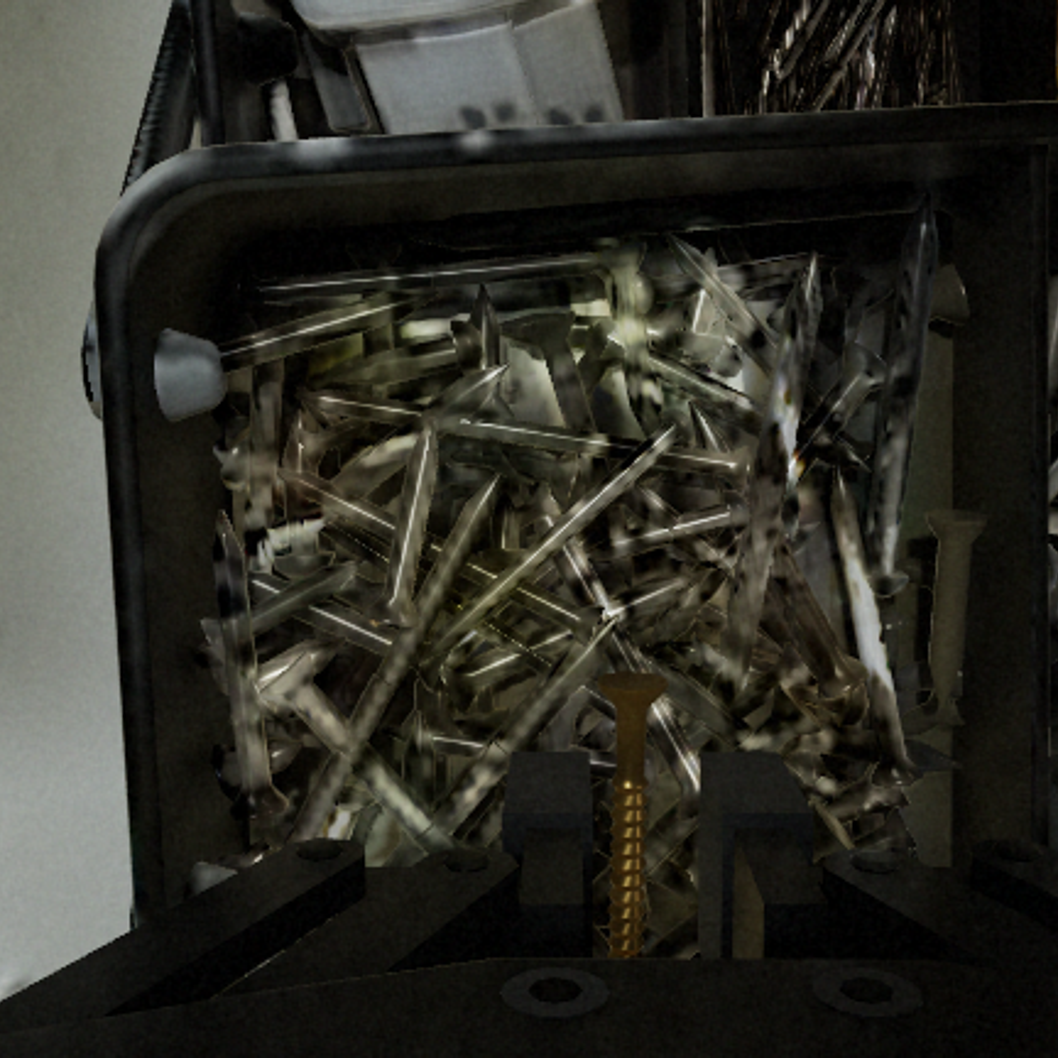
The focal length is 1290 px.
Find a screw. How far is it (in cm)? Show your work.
Position in the image: (946, 657)
Opposite edges: (956, 509), (956, 678)
Size in pixels = 678 - 509 = 169 px
True size: about 1.6 cm
Depth = focal length * true size / size in pixels = 1290 * 1.6 / 169 = 12.2 cm
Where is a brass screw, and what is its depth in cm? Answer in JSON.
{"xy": [630, 819], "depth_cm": 12.1}
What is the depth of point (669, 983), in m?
0.063
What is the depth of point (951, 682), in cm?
12.3
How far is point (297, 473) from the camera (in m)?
0.125
